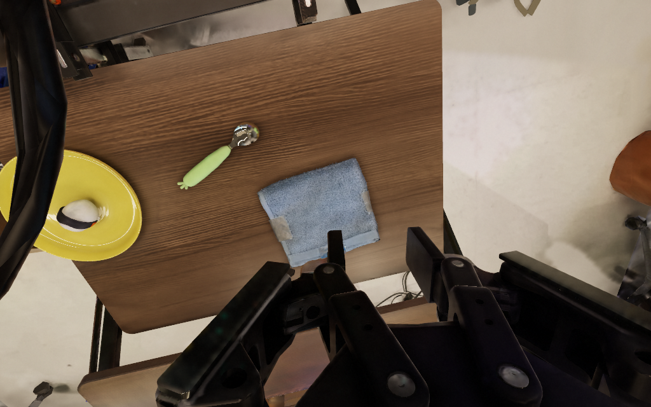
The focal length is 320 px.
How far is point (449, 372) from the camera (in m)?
0.080
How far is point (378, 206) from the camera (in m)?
0.545
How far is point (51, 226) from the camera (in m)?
0.484
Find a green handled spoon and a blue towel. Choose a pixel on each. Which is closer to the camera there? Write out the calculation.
Green handled spoon: at (206, 168), depth ≈ 45.8 cm
Blue towel: at (316, 202), depth ≈ 51.7 cm
Depths: 45.8 < 51.7
Closer: green handled spoon
